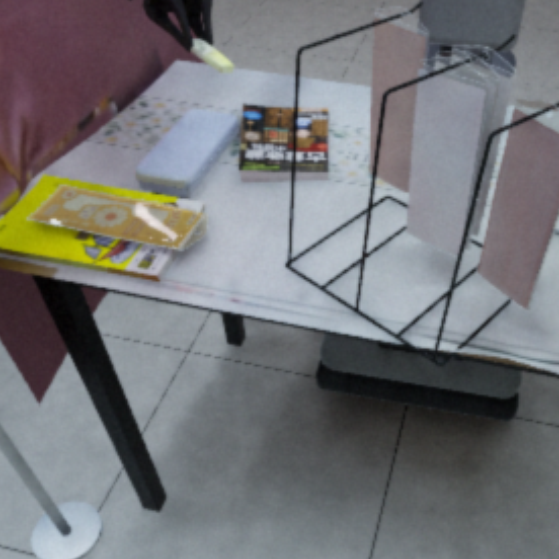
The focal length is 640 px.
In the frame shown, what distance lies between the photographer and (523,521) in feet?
4.299

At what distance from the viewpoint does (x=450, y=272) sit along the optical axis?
833 mm

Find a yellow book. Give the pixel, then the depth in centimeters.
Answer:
(7,240), 91.7 centimeters

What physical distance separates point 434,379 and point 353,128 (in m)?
0.615

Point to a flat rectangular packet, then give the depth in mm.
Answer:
(553, 150), 593 mm

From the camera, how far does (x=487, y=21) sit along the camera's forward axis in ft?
3.455

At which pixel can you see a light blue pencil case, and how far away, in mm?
(187,154), 1017 mm

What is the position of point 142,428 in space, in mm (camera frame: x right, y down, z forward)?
(-320, 366, 1585)

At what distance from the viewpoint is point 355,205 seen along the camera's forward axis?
0.953 metres

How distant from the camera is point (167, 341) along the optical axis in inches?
70.61

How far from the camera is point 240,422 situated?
5.164 feet

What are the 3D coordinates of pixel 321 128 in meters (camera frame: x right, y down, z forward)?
(0.076, -0.245, 1.099)

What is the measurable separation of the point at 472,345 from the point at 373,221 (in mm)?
261

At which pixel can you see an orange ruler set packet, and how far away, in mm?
[102,215], 928 mm

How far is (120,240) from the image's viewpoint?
905 mm

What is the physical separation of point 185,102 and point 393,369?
2.318 feet

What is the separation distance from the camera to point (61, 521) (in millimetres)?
1348
